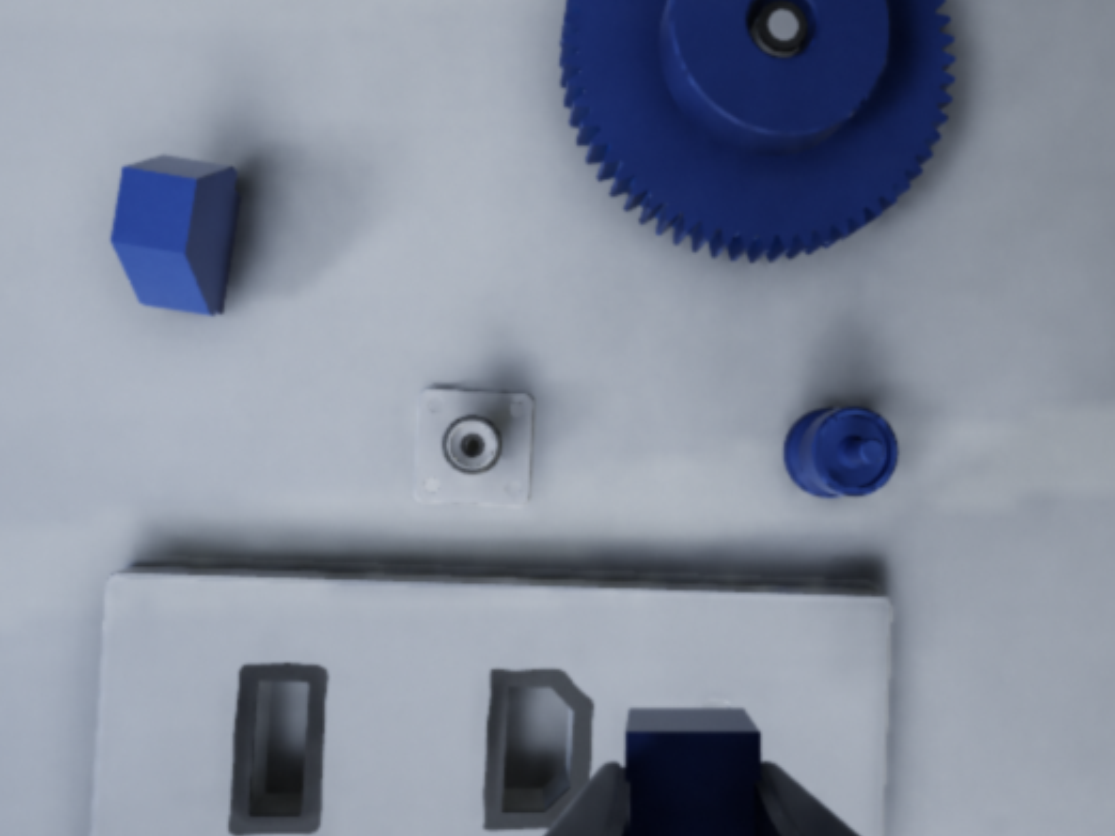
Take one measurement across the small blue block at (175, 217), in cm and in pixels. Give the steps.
Real size: about 2.1 cm
Edges: (161, 307), (185, 158)
Size in the image = sqrt((185 - 161)^2 + (307 - 158)^2) = 151 px
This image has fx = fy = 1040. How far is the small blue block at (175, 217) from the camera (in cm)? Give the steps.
Depth = focal length * real size / size in the image = 1040 * 2.1 / 151 = 14.5 cm
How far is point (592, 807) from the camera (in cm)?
8.1
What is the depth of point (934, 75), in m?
0.166
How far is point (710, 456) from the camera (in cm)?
16.9
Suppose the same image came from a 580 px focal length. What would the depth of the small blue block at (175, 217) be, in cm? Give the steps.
Depth = focal length * real size / size in the image = 580 * 2.1 / 151 = 8.1 cm
